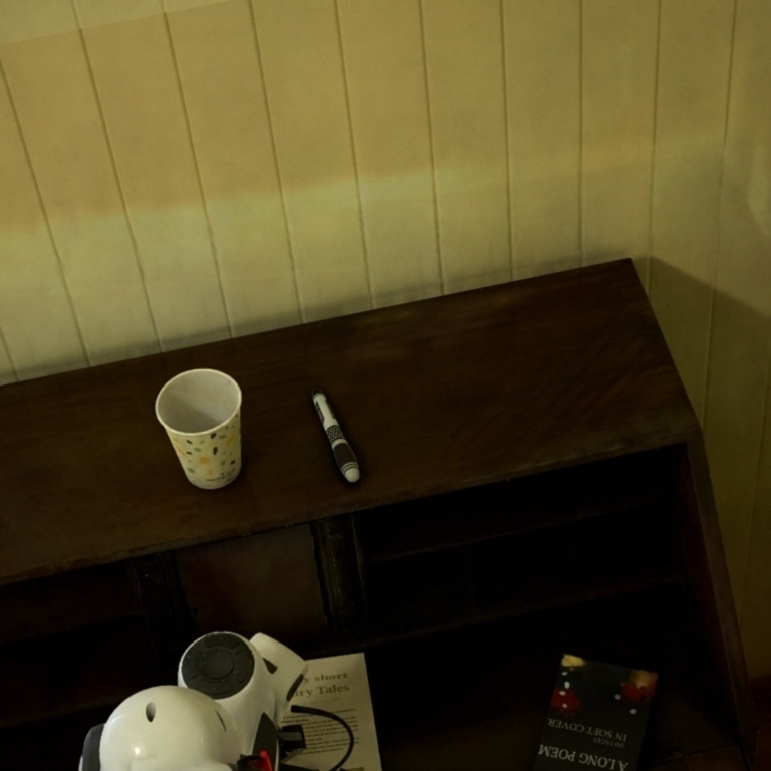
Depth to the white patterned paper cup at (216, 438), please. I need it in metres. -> ~1.94 meters.
